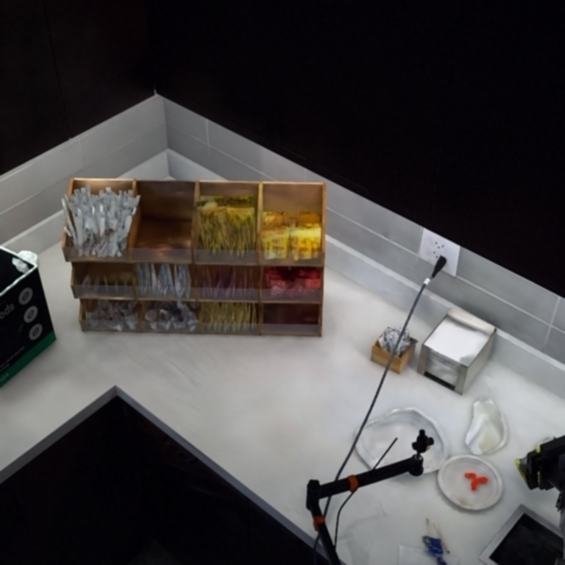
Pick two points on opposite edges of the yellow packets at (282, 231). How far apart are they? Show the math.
True size ≈ 15.1 cm
Endpoints: (261, 231), (321, 231)
Size in the image = 321 - 261 = 60 px
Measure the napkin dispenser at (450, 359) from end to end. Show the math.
True size ≈ 20.1 cm
Endpoints: (438, 383), (473, 316)
Size in the image = √((473 - 438)² + (383 - 316)²) = 76 px
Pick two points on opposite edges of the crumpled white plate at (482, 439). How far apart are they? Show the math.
True size ≈ 9.0 cm
Endpoints: (471, 423), (507, 431)
Size in the image = √((507 - 471)² + (431 - 423)²) = 37 px
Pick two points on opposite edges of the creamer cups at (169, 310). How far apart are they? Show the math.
True size ≈ 11.9 cm
Endpoints: (148, 310), (191, 311)
Size in the image = √((191 - 148)² + (311 - 310)²) = 43 px
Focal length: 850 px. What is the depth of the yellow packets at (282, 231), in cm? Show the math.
Distance = focal length × true size / size in the image = 850 × 15.1 / 60 = 213.9 cm
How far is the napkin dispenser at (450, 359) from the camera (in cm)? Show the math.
Distance = focal length × true size / size in the image = 850 × 20.1 / 76 = 224.8 cm
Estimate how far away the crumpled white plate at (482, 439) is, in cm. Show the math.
Distance = focal length × true size / size in the image = 850 × 9.0 / 37 = 206.8 cm
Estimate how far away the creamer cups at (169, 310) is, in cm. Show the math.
Distance = focal length × true size / size in the image = 850 × 11.9 / 43 = 235.2 cm
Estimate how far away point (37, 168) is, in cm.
249.7
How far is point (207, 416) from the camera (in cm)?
217.6
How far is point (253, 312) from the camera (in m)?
2.328
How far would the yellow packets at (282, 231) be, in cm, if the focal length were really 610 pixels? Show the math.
Distance = focal length × true size / size in the image = 610 × 15.1 / 60 = 153.5 cm
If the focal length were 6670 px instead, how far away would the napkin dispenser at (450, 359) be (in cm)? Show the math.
Distance = focal length × true size / size in the image = 6670 × 20.1 / 76 = 1764.0 cm
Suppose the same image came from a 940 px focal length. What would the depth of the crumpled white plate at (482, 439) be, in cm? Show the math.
Distance = focal length × true size / size in the image = 940 × 9.0 / 37 = 228.6 cm
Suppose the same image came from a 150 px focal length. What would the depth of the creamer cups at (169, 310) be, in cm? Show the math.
Distance = focal length × true size / size in the image = 150 × 11.9 / 43 = 41.5 cm
